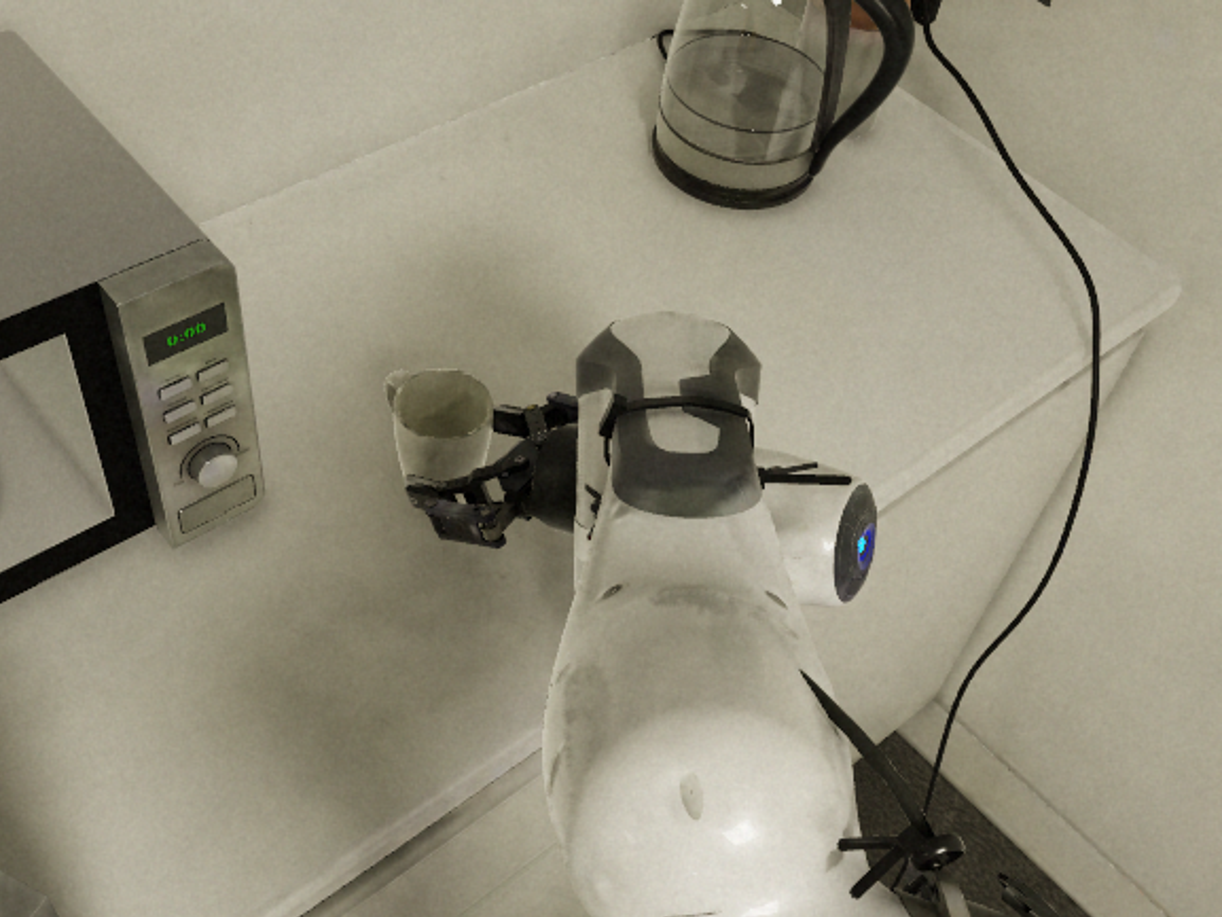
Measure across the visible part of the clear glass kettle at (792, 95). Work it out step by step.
True size ≈ 21.2 cm
Edge pixels: (659, 95), (888, 95)
Size in pixels = 888 - 659 = 229 px
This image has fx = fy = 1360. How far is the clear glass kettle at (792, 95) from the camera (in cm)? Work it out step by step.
Depth = focal length · true size / size in pixels = 1360 · 21.2 / 229 = 125.9 cm
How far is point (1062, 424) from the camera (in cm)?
136.5
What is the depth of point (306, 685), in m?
0.94
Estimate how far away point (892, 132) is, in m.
1.40
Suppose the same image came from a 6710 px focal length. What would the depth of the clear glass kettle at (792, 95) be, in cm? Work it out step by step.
Depth = focal length · true size / size in pixels = 6710 · 21.2 / 229 = 621.2 cm
